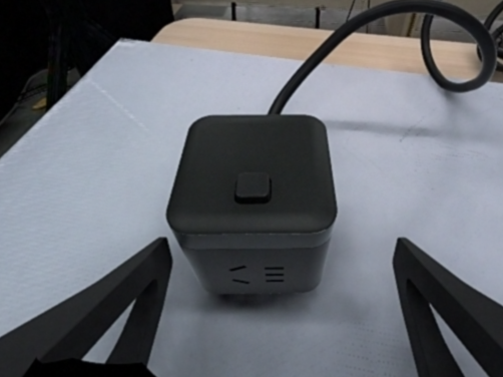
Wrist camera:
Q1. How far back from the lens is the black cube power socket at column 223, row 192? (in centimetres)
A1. 11.8

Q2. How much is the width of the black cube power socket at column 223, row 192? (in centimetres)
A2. 5.9

